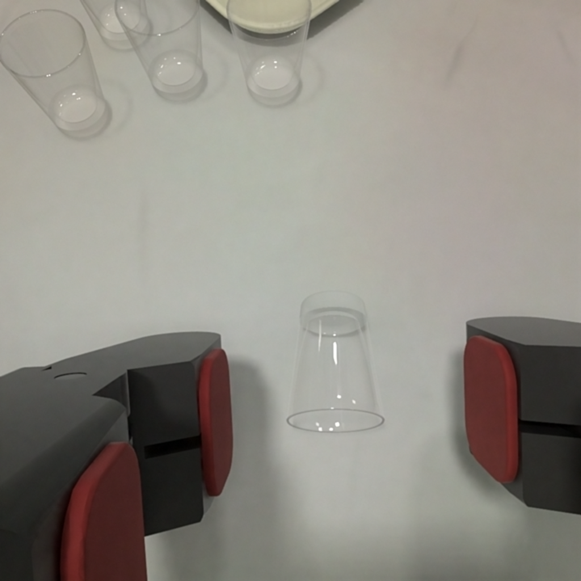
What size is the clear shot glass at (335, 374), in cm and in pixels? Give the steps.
True size ≈ 5.2 cm
Opposite edges: (335, 290), (335, 432)
Size in the image = 432 - 290 = 142 px
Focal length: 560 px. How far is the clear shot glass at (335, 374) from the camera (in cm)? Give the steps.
Depth = focal length · true size / size in the image = 560 · 5.2 / 142 = 20.5 cm
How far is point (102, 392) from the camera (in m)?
0.098
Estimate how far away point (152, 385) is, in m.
0.124
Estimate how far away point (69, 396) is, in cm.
9.3
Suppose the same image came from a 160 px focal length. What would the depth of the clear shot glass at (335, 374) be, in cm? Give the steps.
Depth = focal length · true size / size in the image = 160 · 5.2 / 142 = 5.9 cm
